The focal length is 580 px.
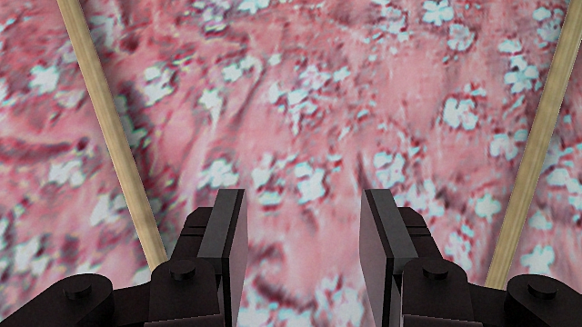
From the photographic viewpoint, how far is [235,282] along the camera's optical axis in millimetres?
131

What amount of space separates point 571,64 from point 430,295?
0.138 m

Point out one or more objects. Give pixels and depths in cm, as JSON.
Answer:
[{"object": "wooden chopstick", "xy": [569, 37], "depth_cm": 20.6}]

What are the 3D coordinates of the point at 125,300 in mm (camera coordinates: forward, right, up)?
(111, -32, -26)

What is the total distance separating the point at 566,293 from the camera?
104mm

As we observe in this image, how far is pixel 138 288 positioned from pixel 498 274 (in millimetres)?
132

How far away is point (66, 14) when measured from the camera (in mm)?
208

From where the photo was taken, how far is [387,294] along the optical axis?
0.398 ft

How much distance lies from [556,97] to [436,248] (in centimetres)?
10.5

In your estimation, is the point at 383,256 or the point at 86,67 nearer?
the point at 383,256

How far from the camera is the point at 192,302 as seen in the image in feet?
0.335

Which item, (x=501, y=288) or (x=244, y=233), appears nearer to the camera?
(x=244, y=233)

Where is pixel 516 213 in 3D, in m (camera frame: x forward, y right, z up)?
(0.200, 0.078, -0.017)

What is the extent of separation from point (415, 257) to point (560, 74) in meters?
0.122

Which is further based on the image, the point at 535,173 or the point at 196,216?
the point at 535,173

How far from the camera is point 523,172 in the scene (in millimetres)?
202

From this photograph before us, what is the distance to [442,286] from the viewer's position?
10.7 centimetres

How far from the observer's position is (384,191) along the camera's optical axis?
148 millimetres
